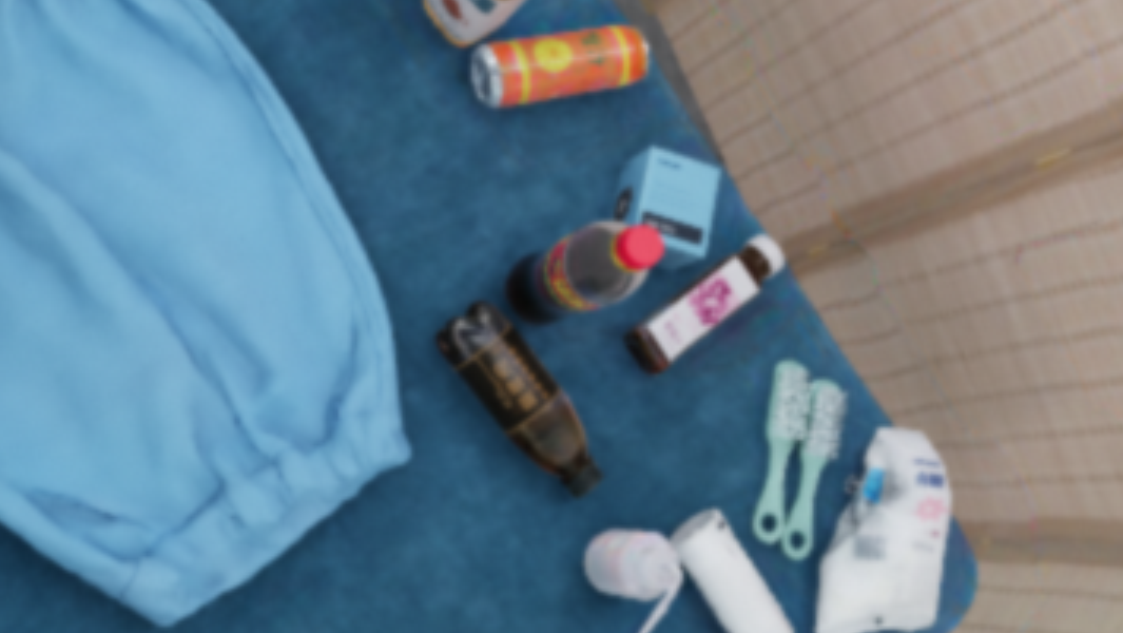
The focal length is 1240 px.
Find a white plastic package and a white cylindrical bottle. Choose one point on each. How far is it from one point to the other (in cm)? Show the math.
White plastic package: pixel (909, 536), depth ≈ 111.4 cm
White cylindrical bottle: pixel (707, 539), depth ≈ 104.7 cm
Gap in the image plane ≈ 18.1 cm
Depth gap = 111.4 − 104.7 = 6.7 cm
Total distance = √(gap in the image plane² + depth gap²) = √(18.1² + 6.7²) = 19.3 cm
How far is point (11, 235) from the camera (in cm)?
87.8
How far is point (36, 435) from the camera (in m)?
0.865
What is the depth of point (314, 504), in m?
0.931
